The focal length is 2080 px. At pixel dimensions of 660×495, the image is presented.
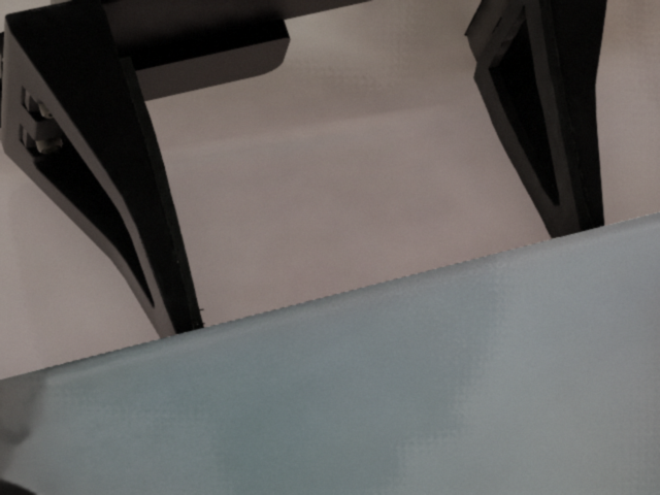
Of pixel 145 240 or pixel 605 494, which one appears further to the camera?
pixel 145 240

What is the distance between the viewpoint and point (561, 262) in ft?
1.50

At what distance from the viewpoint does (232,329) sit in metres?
0.44

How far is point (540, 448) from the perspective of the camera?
1.379 feet

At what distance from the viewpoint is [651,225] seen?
46.7 cm

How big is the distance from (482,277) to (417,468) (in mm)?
56

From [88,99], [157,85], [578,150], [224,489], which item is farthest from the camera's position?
[157,85]

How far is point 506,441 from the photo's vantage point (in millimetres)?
421

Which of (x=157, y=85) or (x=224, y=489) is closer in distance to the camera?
(x=224, y=489)

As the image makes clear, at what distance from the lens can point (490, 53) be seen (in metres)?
0.51

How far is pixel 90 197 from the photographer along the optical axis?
478 millimetres

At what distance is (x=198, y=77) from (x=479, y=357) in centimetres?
11.3

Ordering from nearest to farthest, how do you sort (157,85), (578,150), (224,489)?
(224,489) < (578,150) < (157,85)

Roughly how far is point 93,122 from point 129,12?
41mm

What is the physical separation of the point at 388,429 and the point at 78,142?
9.0cm

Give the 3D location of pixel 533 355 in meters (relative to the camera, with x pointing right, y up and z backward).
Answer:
(0.043, -0.023, -0.438)

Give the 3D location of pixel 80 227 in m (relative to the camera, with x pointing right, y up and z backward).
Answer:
(-0.058, 0.005, -0.482)

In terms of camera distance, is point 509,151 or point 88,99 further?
point 509,151

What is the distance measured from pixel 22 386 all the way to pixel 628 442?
0.410ft

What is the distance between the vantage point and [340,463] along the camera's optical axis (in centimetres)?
41.7

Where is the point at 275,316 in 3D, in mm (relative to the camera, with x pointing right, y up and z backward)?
(-12, -15, -446)

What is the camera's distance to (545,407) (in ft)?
1.40
